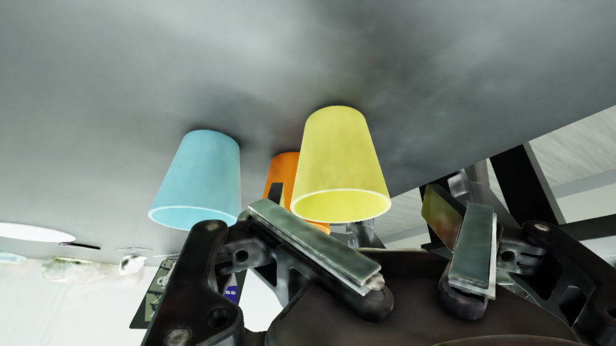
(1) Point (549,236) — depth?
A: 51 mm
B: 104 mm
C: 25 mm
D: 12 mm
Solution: B
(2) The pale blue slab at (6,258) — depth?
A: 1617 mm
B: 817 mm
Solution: B
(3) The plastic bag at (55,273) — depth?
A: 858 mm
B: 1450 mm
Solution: A
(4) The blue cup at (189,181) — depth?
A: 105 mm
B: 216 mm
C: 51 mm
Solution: B
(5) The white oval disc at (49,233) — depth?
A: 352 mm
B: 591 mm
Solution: B
